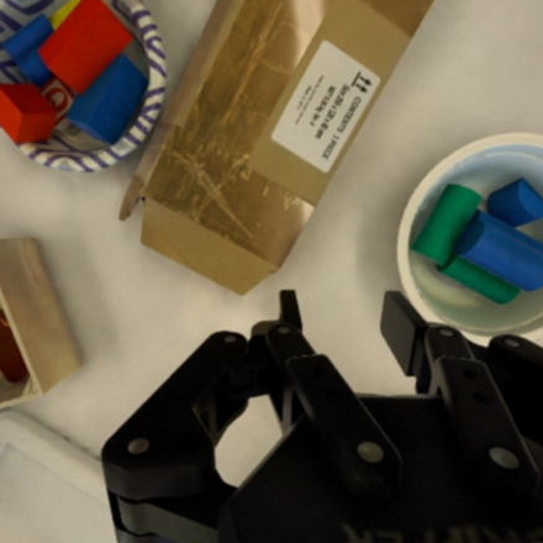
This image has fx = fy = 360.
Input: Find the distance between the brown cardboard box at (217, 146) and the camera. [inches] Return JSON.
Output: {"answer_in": 10.2}
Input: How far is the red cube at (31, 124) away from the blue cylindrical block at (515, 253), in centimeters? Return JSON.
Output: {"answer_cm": 37.1}
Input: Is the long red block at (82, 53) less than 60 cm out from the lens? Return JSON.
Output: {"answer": true}
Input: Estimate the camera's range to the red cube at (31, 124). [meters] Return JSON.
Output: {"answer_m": 0.267}
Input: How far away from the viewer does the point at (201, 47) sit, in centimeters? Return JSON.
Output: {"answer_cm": 26.4}
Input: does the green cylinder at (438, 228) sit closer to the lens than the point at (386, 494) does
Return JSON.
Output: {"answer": false}
